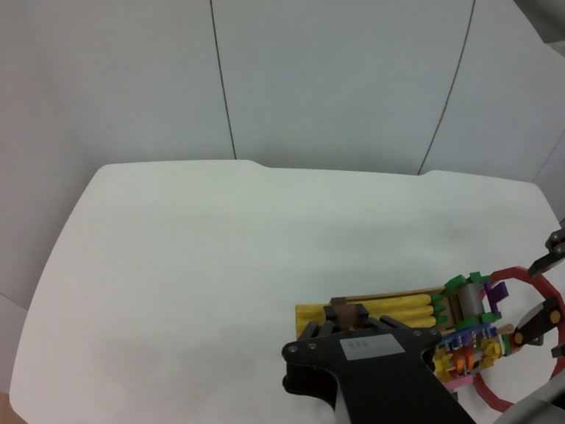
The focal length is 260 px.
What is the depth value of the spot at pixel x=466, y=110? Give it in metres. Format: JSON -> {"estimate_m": 0.371}
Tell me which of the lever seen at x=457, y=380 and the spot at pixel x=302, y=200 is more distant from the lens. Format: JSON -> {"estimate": "spot at pixel x=302, y=200"}
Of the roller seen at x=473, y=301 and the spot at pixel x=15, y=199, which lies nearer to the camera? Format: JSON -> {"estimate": "roller seen at x=473, y=301"}
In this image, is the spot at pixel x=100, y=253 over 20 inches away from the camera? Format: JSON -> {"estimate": false}
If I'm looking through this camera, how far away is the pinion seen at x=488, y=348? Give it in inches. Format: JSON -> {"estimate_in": 6.8}
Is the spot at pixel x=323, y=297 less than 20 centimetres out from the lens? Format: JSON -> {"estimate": false}
